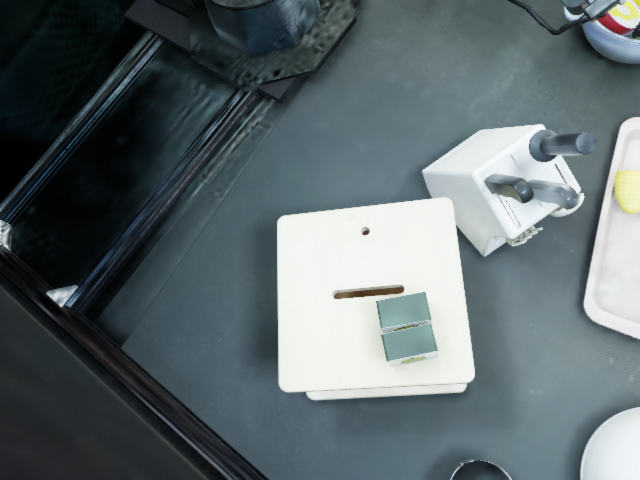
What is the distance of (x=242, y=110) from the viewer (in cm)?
65.0

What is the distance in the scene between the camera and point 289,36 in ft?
2.028

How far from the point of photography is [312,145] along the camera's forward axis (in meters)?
0.619

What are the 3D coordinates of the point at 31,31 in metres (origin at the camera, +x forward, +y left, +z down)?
(0.612, 0.326, -0.236)

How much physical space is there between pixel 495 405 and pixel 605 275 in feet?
0.523

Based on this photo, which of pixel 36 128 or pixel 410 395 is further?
pixel 36 128

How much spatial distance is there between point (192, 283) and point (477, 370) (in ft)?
1.015

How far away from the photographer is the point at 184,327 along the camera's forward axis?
22.80 inches

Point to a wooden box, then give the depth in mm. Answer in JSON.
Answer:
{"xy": [313, 284], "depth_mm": 447}

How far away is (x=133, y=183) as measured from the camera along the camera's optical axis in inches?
25.79

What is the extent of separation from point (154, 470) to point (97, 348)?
0.639 ft

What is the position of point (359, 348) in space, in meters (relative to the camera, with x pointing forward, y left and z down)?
(0.422, -0.031, 0.085)

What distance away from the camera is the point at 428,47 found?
2.065 ft

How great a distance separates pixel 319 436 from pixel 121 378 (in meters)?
0.212

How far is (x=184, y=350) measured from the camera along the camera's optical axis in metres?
0.571

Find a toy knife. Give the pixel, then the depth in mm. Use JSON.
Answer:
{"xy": [559, 190], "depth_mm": 380}

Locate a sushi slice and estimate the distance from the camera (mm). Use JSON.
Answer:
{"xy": [395, 348], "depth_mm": 379}

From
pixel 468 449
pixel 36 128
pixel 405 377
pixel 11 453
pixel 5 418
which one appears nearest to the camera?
pixel 11 453

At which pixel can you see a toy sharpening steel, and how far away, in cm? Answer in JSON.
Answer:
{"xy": [544, 149], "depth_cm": 41.3}

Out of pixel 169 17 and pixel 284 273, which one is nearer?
pixel 284 273

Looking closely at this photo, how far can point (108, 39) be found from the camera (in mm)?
734
